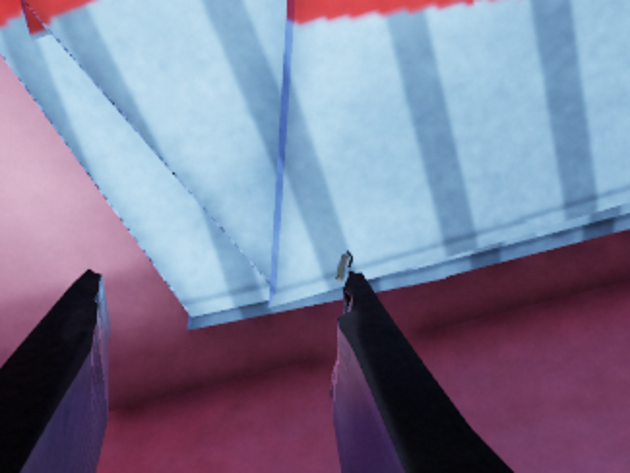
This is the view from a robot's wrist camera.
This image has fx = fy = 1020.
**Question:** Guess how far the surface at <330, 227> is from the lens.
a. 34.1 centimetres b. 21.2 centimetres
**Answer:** b.

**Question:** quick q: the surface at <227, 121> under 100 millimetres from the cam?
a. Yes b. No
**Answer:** b.

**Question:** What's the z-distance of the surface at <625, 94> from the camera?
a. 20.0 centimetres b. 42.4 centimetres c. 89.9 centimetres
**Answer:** a.

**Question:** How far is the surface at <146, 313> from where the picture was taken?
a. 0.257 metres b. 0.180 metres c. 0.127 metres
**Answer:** a.

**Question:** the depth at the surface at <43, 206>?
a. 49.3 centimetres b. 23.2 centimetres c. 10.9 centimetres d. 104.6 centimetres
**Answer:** b.

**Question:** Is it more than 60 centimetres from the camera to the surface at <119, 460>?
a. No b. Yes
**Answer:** a.

